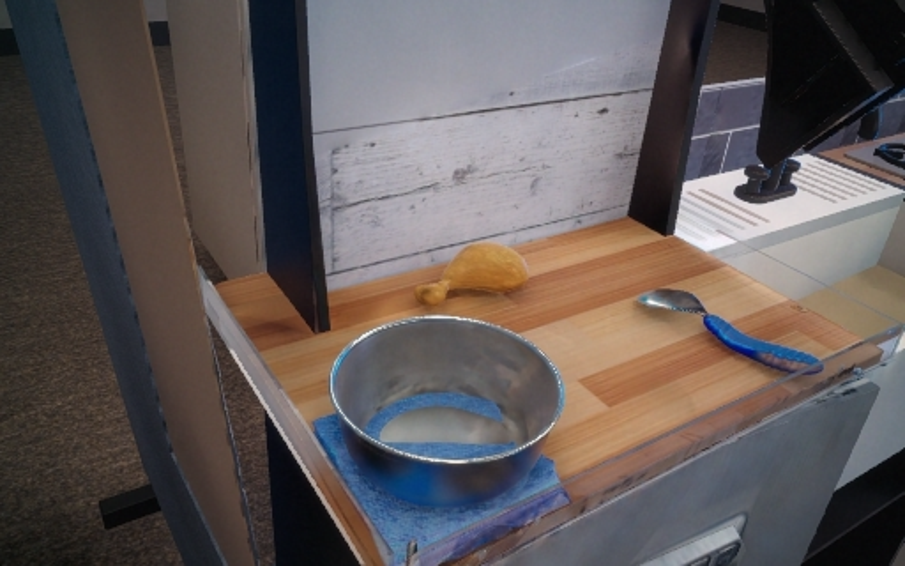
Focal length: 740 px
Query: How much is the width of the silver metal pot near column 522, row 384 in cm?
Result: around 11.0 centimetres
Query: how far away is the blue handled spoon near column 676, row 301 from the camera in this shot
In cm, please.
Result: around 51.9 centimetres
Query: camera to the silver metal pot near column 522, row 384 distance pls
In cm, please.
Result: around 40.6 centimetres
